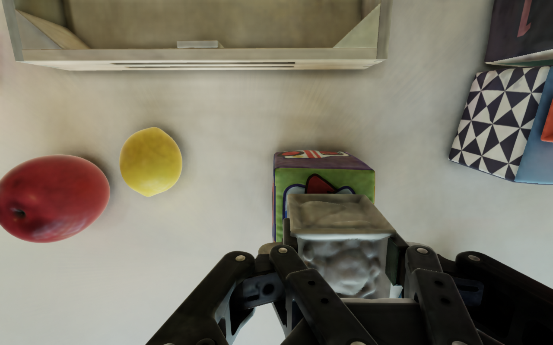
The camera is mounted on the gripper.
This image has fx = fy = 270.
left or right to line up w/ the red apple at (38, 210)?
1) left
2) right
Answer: 1)
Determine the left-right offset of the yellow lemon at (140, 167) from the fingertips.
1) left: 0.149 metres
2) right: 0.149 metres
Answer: 1)
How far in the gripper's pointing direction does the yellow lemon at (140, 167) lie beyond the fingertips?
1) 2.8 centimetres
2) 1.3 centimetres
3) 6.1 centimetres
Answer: 3)
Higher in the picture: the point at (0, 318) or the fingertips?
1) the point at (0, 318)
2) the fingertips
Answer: 2)
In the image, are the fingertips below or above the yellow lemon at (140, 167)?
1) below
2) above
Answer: 1)
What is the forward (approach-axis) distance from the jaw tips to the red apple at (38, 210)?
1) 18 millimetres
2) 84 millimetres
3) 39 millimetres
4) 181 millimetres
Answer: 3)
